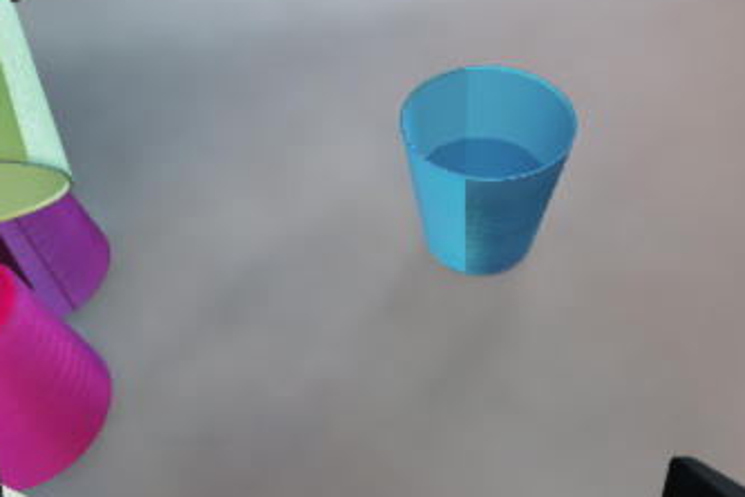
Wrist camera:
Prompt: The blue plastic cup located at (x=493, y=213) - right of the hand or not?
A: Yes
B: No
Response: A

Prompt: The point at (x=493, y=303) - right of the hand or not?
A: Yes
B: No
Response: A

Prompt: I need the approach-axis distance from the fingertips to the blue plastic cup located at (x=493, y=213).
A: 7.8 inches
B: 4.4 inches
Response: A

Prompt: how far ahead of the gripper tips is the point at (x=493, y=303) along its axis
A: 8.6 inches
B: 23.6 inches
C: 39.1 inches
D: 14.3 inches
Response: A

